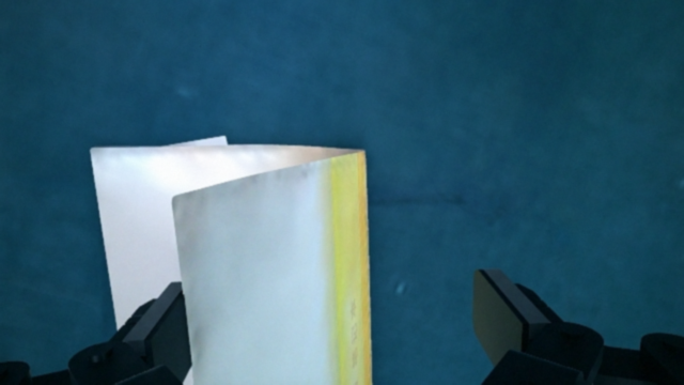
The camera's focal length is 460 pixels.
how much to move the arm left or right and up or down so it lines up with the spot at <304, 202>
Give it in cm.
1 centimetre to the left, 2 centimetres up
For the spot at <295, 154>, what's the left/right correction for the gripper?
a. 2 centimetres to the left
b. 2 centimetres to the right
a.
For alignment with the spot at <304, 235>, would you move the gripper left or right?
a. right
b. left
b.
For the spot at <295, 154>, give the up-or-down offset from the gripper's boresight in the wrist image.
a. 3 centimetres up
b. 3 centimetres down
a.
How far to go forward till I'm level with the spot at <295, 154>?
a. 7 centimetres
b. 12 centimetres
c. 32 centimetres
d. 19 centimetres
b.
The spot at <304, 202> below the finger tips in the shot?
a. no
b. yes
a.
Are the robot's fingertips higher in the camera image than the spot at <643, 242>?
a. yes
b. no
b.
